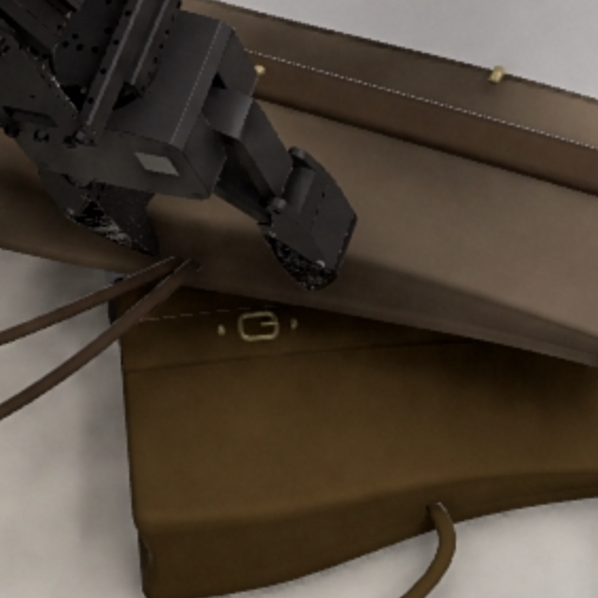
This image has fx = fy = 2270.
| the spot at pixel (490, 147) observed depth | 100.5 centimetres |
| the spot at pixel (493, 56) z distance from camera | 105.0 centimetres |
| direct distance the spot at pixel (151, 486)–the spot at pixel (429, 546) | 12.5 centimetres |
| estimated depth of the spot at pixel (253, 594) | 94.4 centimetres |
